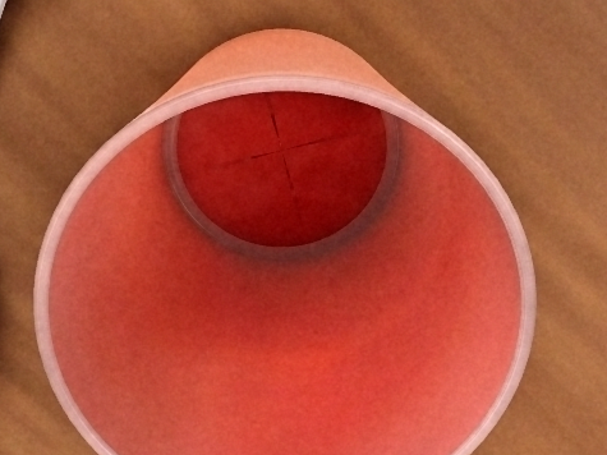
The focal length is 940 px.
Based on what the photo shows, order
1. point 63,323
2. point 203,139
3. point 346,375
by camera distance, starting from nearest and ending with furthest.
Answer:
1. point 63,323
2. point 346,375
3. point 203,139

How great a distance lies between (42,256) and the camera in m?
0.08

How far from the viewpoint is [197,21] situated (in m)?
0.12

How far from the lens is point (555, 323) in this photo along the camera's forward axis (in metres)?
0.14

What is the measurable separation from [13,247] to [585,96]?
81 millimetres

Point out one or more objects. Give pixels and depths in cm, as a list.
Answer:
- pink cup [354,226]: 13.1 cm

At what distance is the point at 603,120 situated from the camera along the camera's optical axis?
127mm

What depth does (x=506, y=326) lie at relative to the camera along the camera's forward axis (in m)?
0.09

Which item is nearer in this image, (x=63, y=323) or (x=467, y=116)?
(x=63, y=323)

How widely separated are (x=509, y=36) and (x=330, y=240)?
0.119 ft

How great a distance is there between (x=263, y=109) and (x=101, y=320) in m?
0.04

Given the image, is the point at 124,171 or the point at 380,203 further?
the point at 380,203

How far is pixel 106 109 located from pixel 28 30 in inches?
0.55

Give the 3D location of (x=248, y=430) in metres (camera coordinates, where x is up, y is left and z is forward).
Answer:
(-0.021, 0.006, 0.098)

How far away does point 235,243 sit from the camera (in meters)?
0.13

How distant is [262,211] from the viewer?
13.0cm

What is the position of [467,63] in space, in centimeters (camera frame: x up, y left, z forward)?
(2.1, -2.1, 12.4)

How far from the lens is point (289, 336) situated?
0.12m
